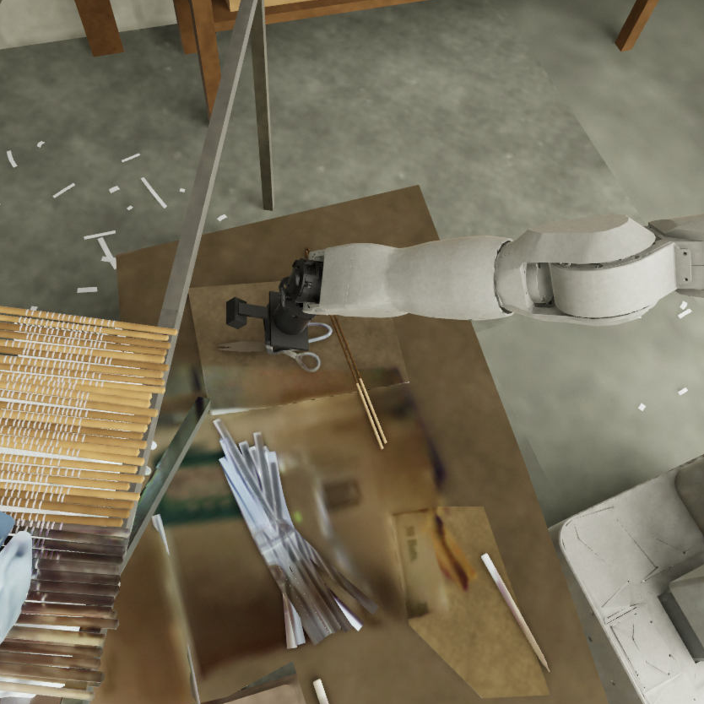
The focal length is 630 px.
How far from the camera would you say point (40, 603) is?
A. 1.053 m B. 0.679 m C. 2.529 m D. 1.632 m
B.
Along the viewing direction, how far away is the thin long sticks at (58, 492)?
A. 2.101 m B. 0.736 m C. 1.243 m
B.
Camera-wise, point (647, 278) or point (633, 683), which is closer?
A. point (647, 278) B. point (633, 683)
A.
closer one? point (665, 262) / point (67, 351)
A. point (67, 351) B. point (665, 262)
B.
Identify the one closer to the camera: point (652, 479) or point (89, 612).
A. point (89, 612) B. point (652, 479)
A.
